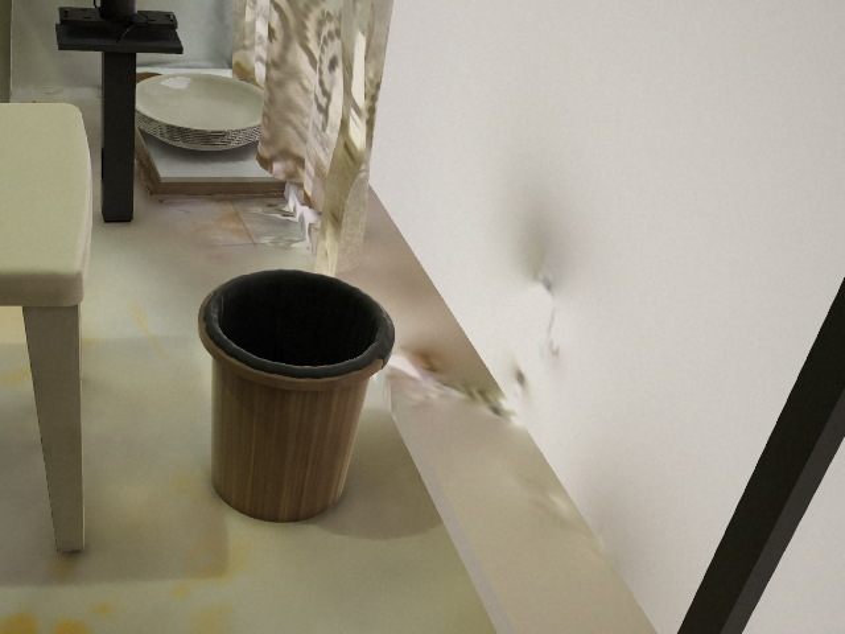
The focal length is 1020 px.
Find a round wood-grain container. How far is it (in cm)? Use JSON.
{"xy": [264, 440], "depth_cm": 126.0}
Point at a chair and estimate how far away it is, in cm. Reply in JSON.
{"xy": [12, 181], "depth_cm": 113.9}
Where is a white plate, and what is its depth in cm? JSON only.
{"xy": [172, 106], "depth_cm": 222.7}
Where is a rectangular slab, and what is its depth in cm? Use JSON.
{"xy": [152, 185], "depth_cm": 204.4}
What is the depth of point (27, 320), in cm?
102.6
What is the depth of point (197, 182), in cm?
205.3
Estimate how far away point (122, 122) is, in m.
1.840
